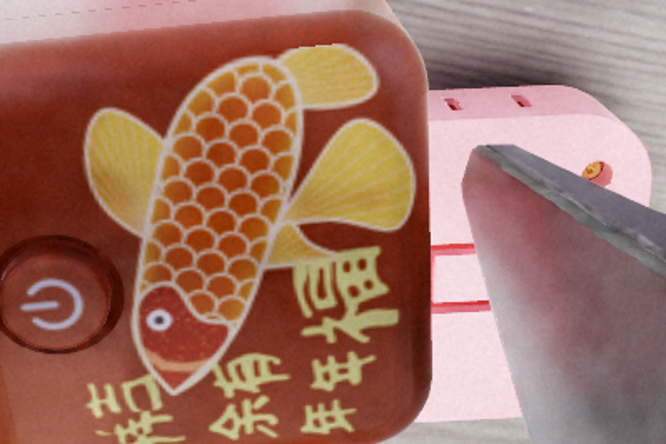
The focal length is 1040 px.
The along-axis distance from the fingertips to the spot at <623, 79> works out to 1.7 in.
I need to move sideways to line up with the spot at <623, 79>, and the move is 3.4 in to the right.
